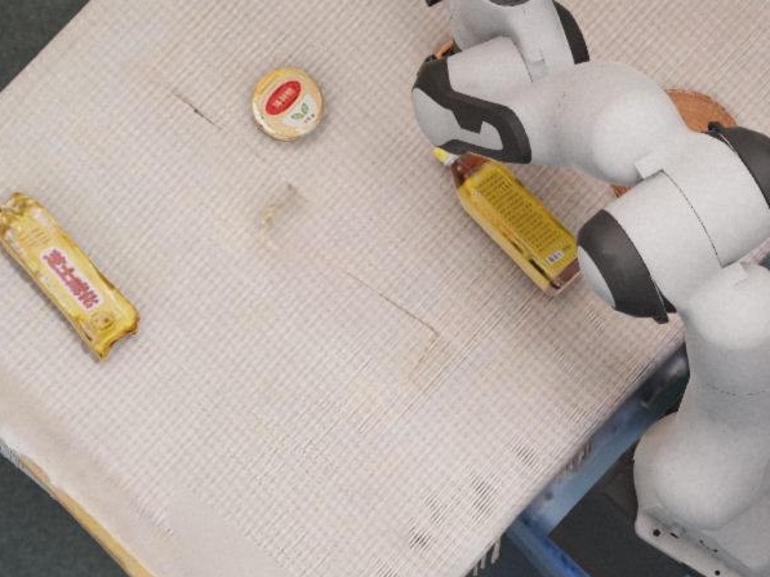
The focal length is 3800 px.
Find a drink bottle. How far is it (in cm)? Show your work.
Pixel: (499, 211)
Endpoints: (491, 236), (534, 194)
Apparent span = sqrt((534 - 491)**2 + (236 - 194)**2) = 60 px
Physical span ~ 6.7 cm
Distance = focal length * physical span / apparent span = 3800 * 6.7 / 60 = 424.3 cm
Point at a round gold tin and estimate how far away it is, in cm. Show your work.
Pixel: (272, 107)
Endpoints: (287, 68), (287, 141)
Apparent span = 141 - 68 = 73 px
Physical span ~ 8.2 cm
Distance = focal length * physical span / apparent span = 3800 * 8.2 / 73 = 426.8 cm
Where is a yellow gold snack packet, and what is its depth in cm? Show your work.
Pixel: (45, 260)
Endpoints: (1, 205), (121, 338)
Apparent span = sqrt((121 - 1)**2 + (338 - 205)**2) = 179 px
Physical span ~ 19.8 cm
Distance = focal length * physical span / apparent span = 3800 * 19.8 / 179 = 420.3 cm
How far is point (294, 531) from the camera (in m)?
4.121
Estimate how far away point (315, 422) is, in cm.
414.2
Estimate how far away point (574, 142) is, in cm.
359.2
